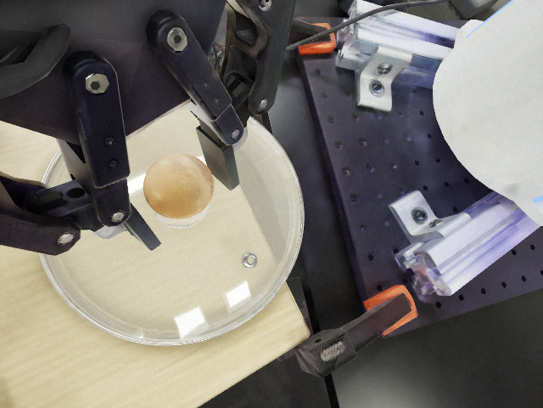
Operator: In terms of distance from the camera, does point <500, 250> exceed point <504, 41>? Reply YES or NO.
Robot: YES
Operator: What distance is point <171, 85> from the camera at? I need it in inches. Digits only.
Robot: 4.1
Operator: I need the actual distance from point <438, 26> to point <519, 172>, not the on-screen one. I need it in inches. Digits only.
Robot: 6.5
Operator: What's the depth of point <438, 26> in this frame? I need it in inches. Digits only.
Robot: 11.7
